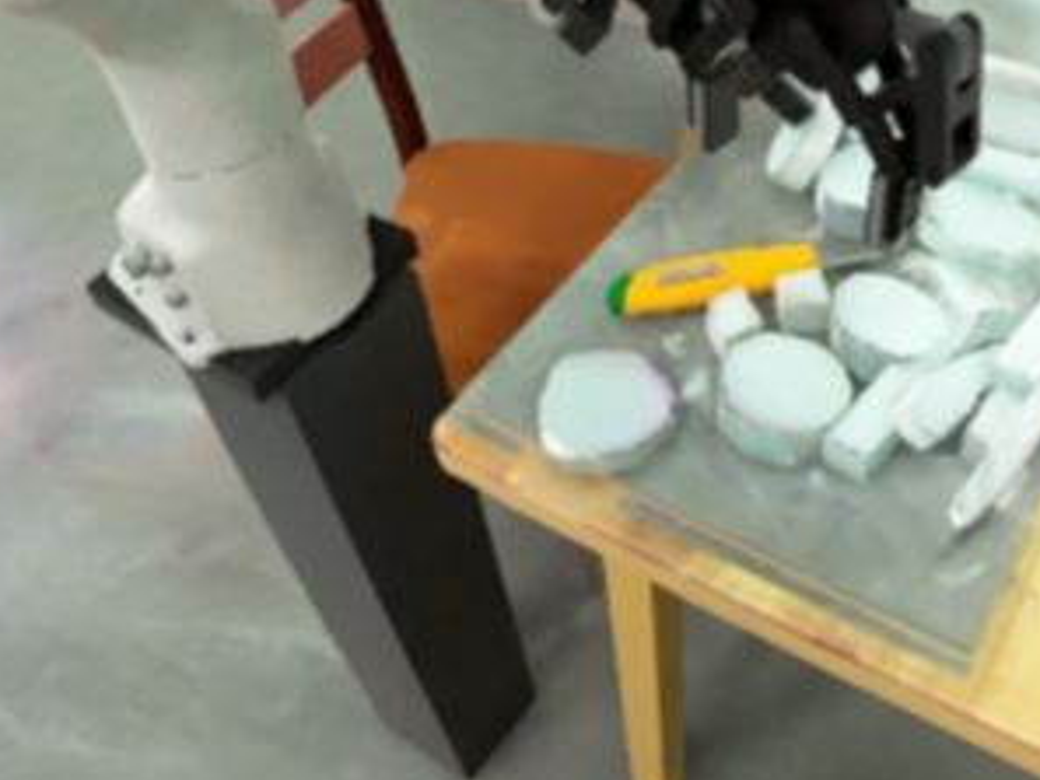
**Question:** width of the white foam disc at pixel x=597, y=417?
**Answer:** 8.1cm

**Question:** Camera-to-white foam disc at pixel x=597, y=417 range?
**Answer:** 63.0cm

